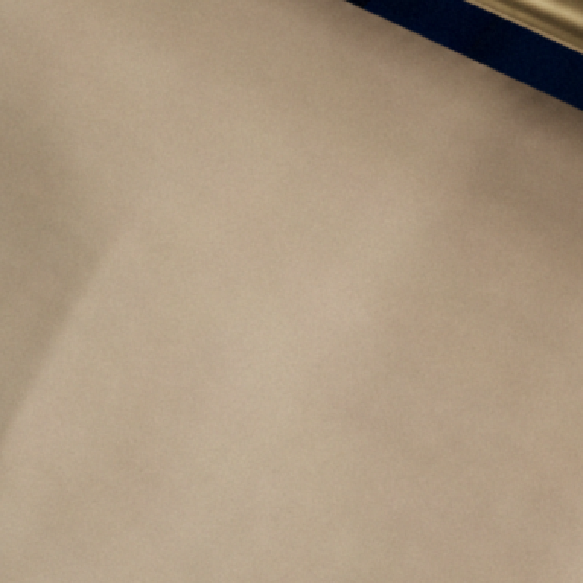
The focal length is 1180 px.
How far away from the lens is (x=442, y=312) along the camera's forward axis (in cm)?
45.1

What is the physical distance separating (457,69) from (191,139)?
0.115 meters

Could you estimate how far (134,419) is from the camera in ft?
1.423

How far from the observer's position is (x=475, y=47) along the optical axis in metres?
0.967

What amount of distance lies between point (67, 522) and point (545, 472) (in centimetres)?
17.0

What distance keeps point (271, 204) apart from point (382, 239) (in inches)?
1.81

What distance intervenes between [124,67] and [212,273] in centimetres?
10.4

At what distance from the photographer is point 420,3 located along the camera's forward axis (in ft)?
2.533

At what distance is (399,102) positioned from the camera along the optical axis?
487 mm

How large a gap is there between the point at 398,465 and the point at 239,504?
58 mm

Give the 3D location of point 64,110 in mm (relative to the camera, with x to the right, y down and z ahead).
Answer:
(-95, -76, 485)

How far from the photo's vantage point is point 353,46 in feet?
1.633

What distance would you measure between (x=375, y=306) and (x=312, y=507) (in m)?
0.080

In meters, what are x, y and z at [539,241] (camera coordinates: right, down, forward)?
(0.095, -0.020, 0.463)

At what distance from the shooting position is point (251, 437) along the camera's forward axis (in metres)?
0.432

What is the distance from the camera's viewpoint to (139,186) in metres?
0.471

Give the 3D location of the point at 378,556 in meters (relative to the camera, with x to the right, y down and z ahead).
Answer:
(0.030, 0.091, 0.416)

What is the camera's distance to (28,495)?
16.62 inches
